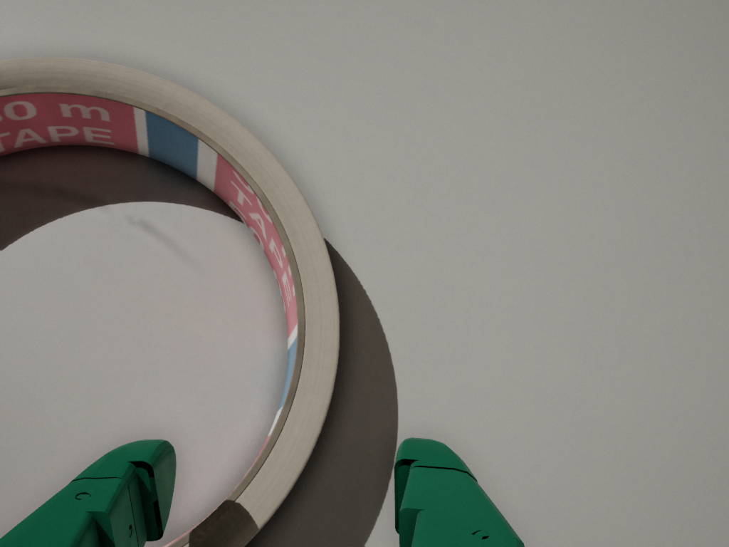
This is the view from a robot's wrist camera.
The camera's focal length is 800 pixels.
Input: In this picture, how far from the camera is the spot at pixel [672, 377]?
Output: 159 mm.
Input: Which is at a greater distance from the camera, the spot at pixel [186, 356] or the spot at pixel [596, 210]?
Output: The spot at pixel [596, 210].
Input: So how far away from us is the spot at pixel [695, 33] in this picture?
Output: 182 mm.
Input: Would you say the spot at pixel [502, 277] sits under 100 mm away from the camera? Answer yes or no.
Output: No.
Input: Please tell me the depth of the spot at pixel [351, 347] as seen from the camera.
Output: 149 mm.
